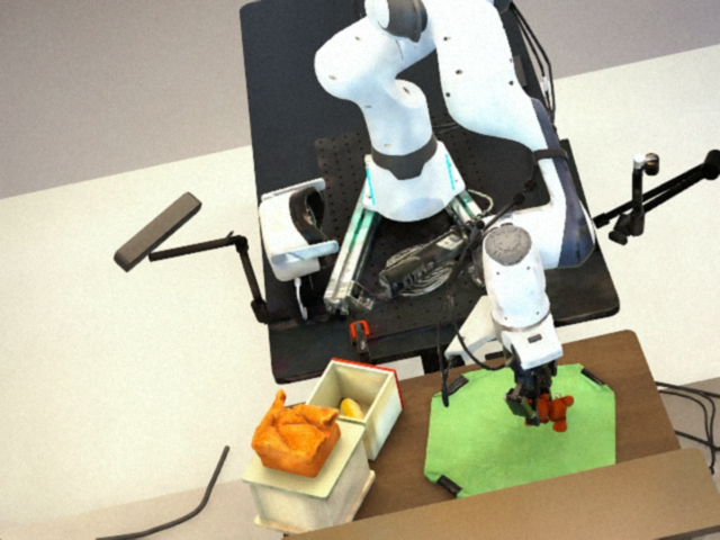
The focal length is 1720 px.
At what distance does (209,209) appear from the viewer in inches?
178.36

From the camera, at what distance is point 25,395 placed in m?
4.09

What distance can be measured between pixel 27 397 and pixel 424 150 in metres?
1.50

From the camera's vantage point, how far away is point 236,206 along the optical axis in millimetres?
4521

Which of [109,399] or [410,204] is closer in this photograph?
[410,204]

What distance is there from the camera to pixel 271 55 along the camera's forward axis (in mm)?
3667

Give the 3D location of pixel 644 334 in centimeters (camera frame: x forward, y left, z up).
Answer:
(388.5, -64.3, -14.6)

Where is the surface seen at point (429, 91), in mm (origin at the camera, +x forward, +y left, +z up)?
(3466, -140, 360)

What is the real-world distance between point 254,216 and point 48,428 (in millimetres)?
832

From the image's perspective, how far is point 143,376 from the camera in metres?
4.07

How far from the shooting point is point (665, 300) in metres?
3.96

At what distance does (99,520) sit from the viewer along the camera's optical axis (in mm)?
3736

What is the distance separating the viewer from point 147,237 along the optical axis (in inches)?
108.59

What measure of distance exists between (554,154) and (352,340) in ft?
1.92

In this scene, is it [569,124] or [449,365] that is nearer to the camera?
[449,365]

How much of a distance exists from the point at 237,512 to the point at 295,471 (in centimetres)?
113.4

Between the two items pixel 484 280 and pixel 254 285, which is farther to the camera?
pixel 254 285
